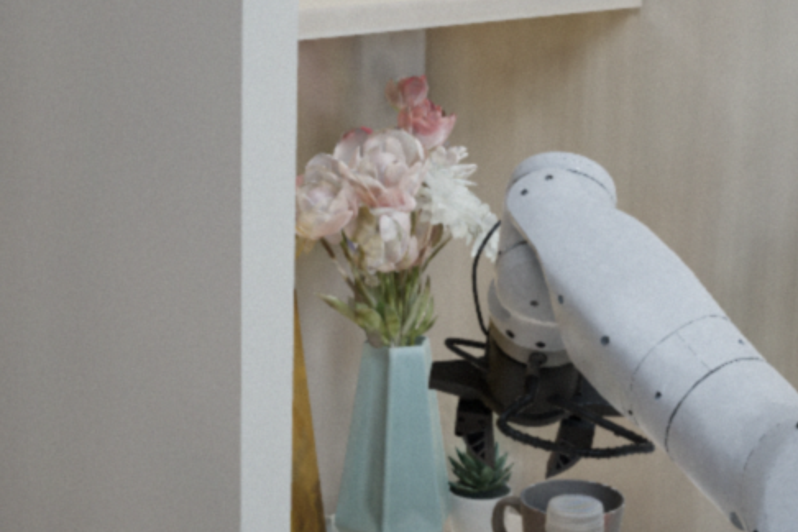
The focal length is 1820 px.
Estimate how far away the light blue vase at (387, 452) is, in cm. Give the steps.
Physical size ~ 9.0 cm
Endpoints: (346, 445), (444, 462)
Size in the image = sqrt((444 - 346)**2 + (462 - 445)**2) = 99 px
Depth = focal length * physical size / size in the image = 1820 * 9.0 / 99 = 165.5 cm
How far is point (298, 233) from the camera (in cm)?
147.0
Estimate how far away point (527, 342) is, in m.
1.246
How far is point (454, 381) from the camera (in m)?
1.337
